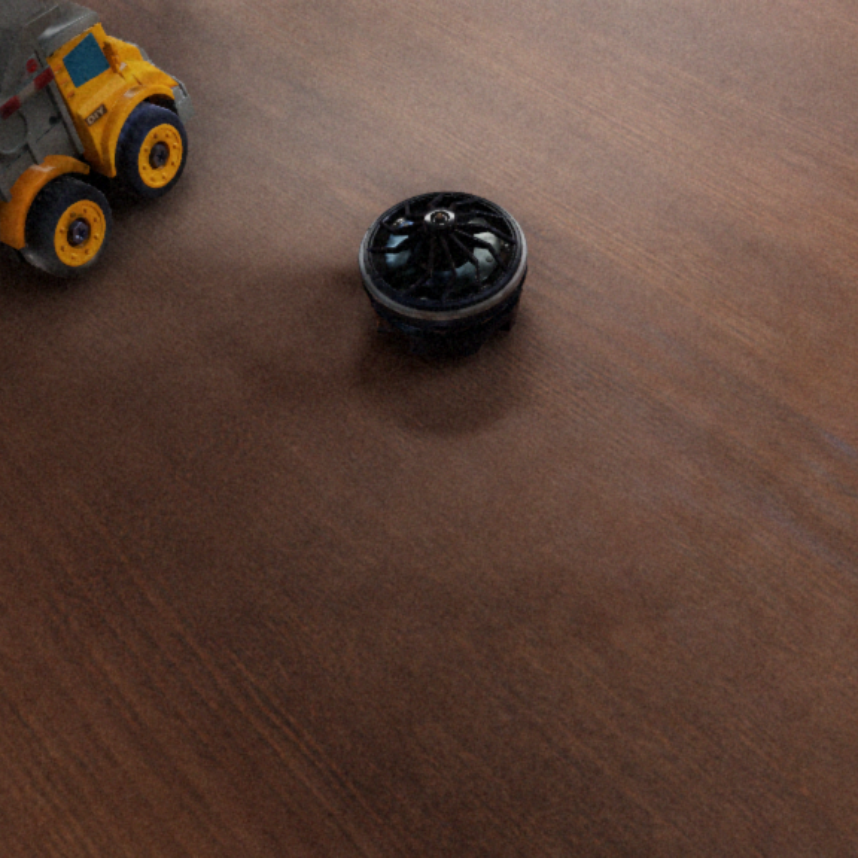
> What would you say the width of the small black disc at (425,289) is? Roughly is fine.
approximately 5 cm
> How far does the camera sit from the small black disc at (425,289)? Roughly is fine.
approximately 29 cm
